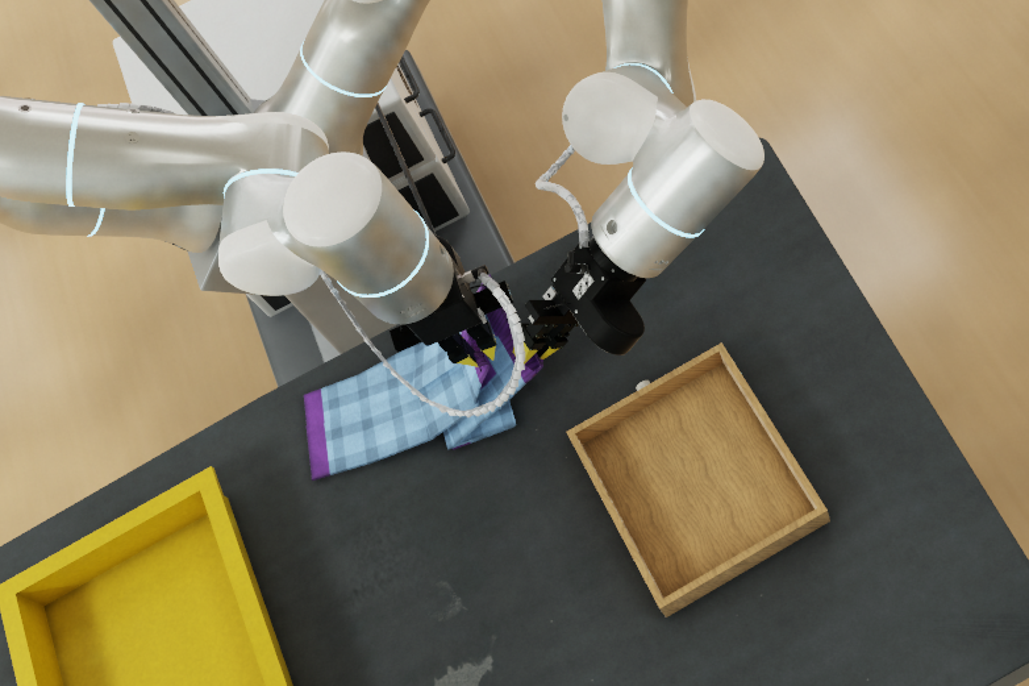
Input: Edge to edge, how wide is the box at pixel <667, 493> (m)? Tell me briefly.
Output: 0.2 m wide.
